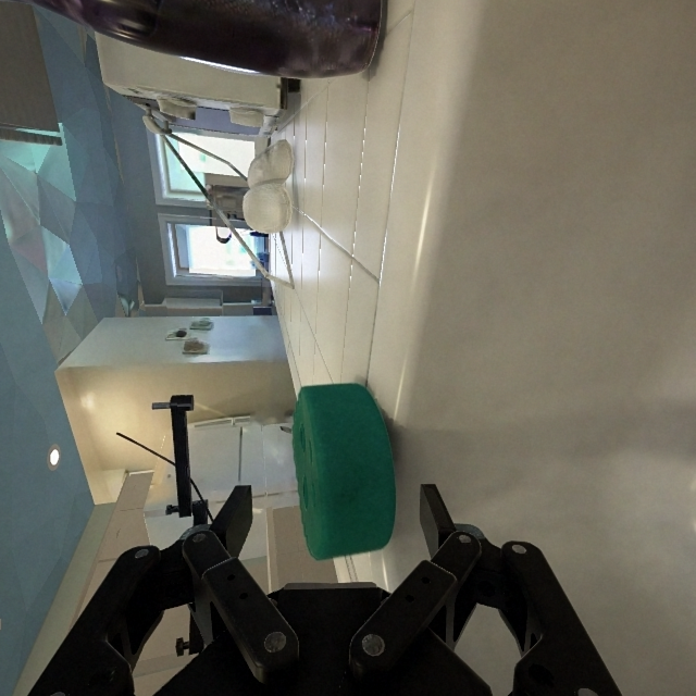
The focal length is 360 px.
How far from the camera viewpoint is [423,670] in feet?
0.301

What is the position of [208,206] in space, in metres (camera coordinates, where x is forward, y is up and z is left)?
(0.862, 0.338, 0.333)

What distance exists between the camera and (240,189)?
866 millimetres

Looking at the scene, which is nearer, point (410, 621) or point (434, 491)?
point (410, 621)

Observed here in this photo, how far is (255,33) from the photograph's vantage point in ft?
0.502

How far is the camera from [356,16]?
0.532 ft

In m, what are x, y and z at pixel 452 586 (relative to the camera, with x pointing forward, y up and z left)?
(0.114, -0.075, -0.033)

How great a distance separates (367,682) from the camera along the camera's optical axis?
87 millimetres

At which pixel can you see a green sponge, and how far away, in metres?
[347,412], 0.189 metres

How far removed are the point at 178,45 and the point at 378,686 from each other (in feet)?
0.779

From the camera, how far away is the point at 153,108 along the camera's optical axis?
1.605 ft

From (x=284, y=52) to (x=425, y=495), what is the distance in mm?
210

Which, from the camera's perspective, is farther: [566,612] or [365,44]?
[365,44]

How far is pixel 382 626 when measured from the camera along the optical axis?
3.82 inches

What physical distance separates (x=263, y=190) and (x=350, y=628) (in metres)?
0.461

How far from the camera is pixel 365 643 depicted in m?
0.092

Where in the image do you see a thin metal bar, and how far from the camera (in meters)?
[261,268], 0.552 meters

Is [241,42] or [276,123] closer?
[241,42]
